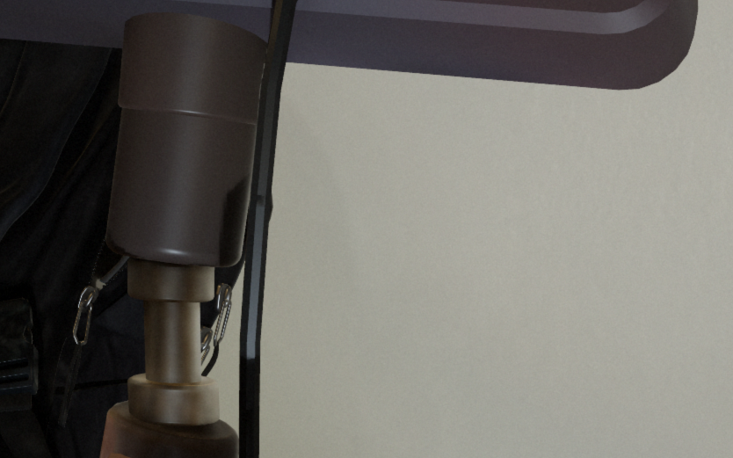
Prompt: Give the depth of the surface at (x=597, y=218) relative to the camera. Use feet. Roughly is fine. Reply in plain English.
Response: The surface at (x=597, y=218) lies at roughly 4 feet from the camera.

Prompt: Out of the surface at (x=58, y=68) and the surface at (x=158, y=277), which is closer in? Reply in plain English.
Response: Between the surface at (x=58, y=68) and the surface at (x=158, y=277), the one that comes first in depth is the surface at (x=158, y=277).

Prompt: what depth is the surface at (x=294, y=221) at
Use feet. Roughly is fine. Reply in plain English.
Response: Along the camera's viewing axis, the surface at (x=294, y=221) is 4 feet out.

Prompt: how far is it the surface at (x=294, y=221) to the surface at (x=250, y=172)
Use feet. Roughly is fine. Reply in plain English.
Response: The 3D distance between the surface at (x=294, y=221) and the surface at (x=250, y=172) comes to 3 feet.

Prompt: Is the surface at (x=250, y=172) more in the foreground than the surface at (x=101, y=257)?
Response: Yes.

